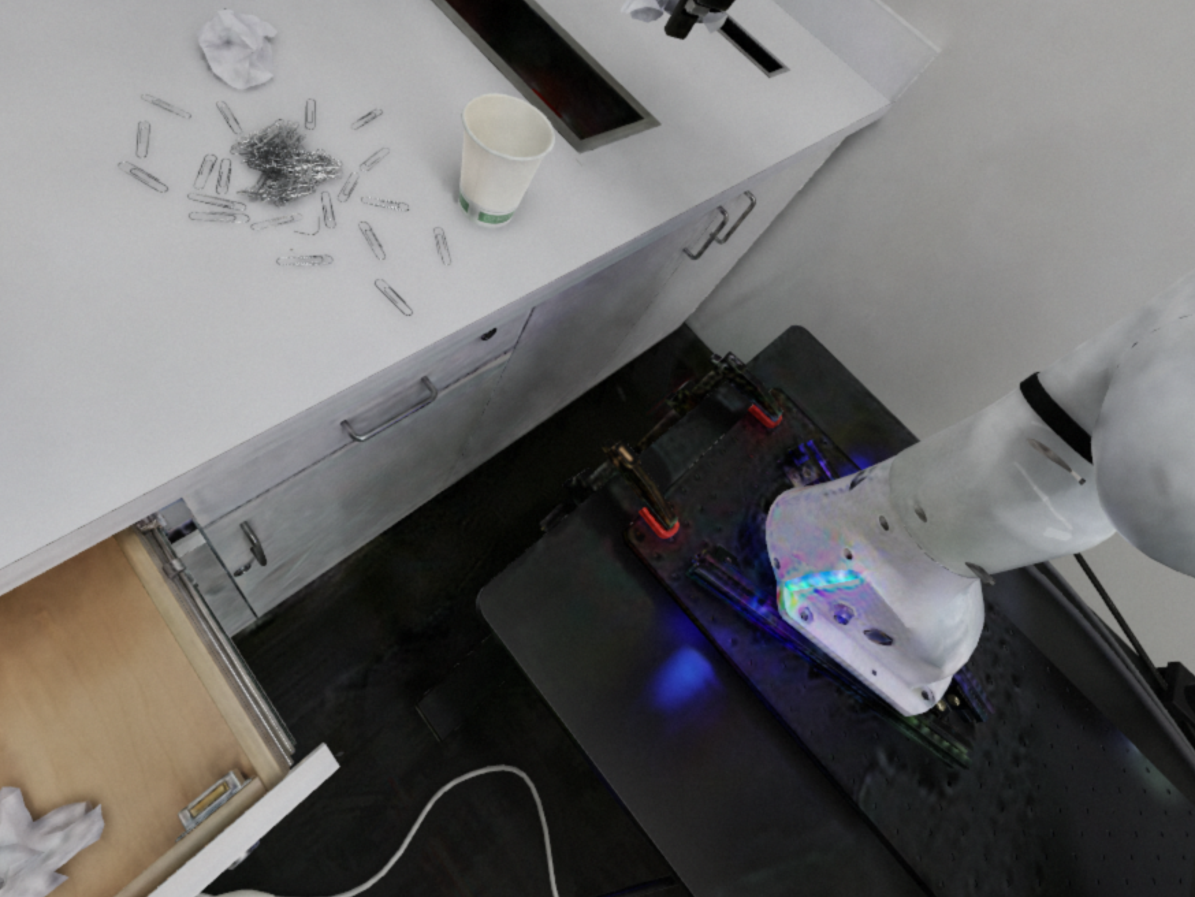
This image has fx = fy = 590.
To grasp the white cup seen at (506, 122), the gripper must open about 7.6 centimeters.
The real-world distance between the crumpled paper seen at (19, 871) and the white cup seen at (506, 122) is approximately 68.9 centimeters.
The white cup seen at (506, 122) appears at a camera distance of 59.0 centimeters.
The distance between the camera and the crumpled paper seen at (19, 871) comes out to 38.6 centimeters.
